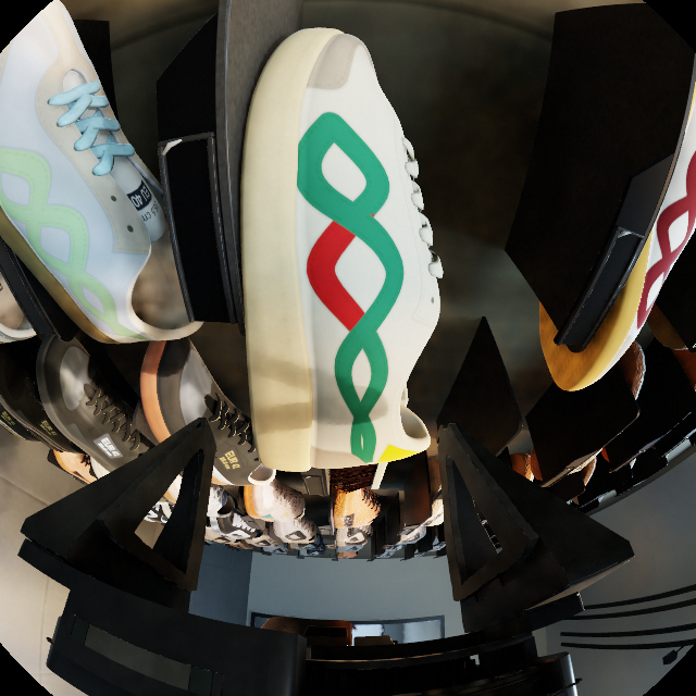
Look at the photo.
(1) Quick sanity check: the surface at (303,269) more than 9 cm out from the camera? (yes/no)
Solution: yes
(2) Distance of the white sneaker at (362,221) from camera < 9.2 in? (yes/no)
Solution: yes
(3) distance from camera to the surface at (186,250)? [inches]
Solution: 4.2 in
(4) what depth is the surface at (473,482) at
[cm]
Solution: 7.9 cm
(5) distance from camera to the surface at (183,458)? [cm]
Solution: 9.0 cm
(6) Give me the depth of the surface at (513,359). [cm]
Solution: 35.8 cm
